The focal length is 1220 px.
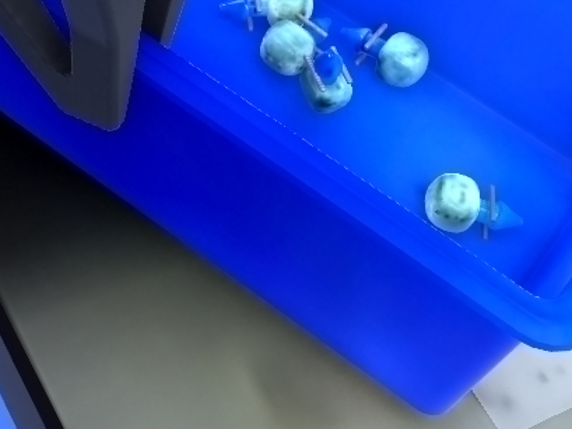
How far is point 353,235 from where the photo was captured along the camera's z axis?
230 millimetres

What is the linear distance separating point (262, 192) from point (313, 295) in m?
0.03

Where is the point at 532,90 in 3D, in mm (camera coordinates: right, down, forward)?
(60, -30, 300)

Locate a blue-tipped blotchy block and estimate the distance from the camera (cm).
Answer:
(449,211), 27.8 cm

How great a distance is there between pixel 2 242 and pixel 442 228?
0.10 metres

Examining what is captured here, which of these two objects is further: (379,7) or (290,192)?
(379,7)

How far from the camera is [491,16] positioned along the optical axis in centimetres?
29.3

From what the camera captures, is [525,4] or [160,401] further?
[525,4]

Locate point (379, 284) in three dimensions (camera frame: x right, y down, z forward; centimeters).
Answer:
(1.8, 1.3, 23.6)

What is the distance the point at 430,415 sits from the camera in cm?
26.4

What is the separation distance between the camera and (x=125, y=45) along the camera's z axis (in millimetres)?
213

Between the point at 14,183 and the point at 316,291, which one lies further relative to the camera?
the point at 14,183

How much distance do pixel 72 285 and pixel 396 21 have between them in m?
0.11

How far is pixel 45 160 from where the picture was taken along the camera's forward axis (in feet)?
0.91

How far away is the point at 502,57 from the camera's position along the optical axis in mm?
298

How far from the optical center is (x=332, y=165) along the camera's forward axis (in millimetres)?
219

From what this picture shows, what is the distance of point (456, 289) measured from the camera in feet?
0.70
